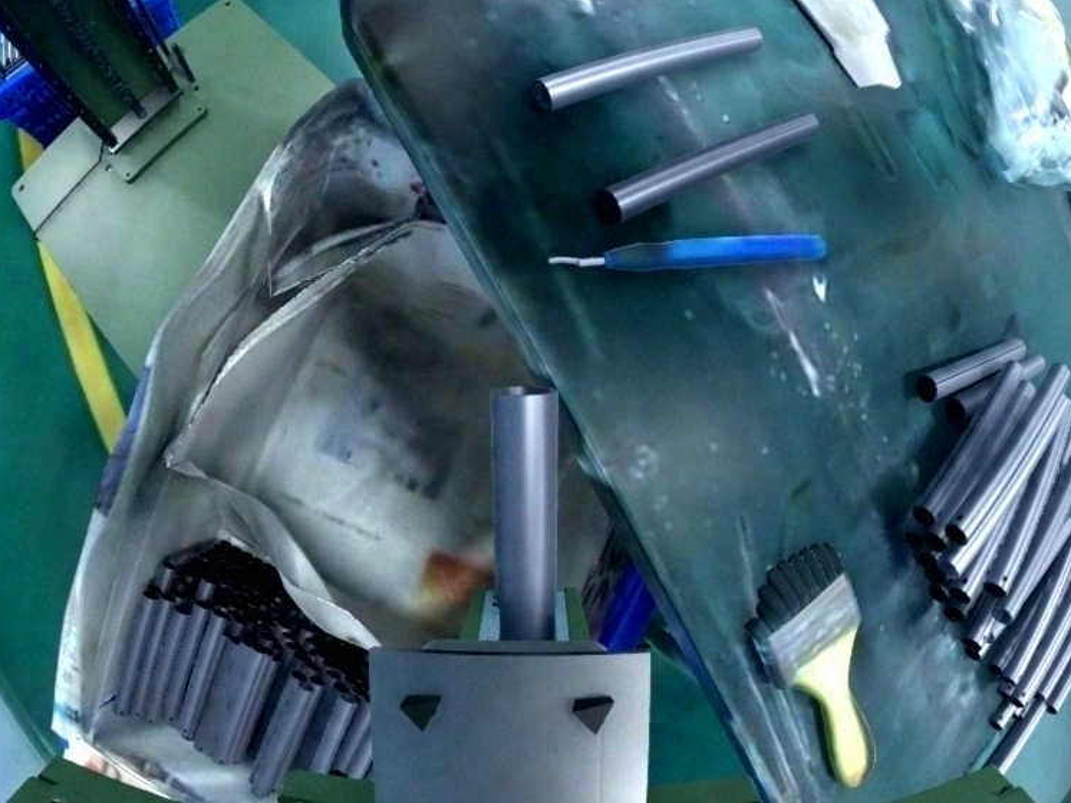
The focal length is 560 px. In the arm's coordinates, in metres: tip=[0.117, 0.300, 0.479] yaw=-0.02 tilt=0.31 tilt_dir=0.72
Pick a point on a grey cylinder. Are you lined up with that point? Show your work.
Grey cylinder: pixel (760, 147)
Spot straight below the gripper: (430, 469)
Error right in the picture ≈ 0.126 m
Error up in the picture ≈ 0.190 m
Picture right, in the arm's axes = (cos(yaw), sin(yaw)) = (cos(-0.02), sin(-0.02)) = (1.000, -0.020)
Picture up, in the arm's axes = (-sin(yaw), cos(yaw)) = (0.020, 1.000)
Move = error right × picture right + error up × picture up = 0.126 × (1.000, -0.020) + 0.190 × (0.020, 1.000) = (0.130, 0.187) m
New position = tip + move = (0.117, 0.300) + (0.130, 0.187) = (0.247, 0.487) m
Distance to move = √(0.130² + 0.187²) = 0.228 m
Lined up (within 0.02 m)? 0.228 ≥ 0.02, so no
